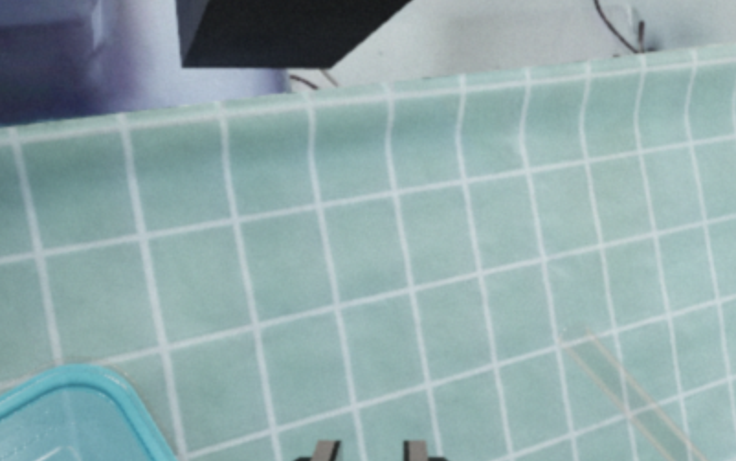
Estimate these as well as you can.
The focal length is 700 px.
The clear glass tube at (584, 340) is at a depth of 355 millimetres.
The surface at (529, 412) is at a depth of 366 millimetres.
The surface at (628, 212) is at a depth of 394 millimetres.
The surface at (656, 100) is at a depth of 400 millimetres.
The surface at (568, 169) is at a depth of 380 millimetres.
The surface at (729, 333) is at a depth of 416 millimetres.
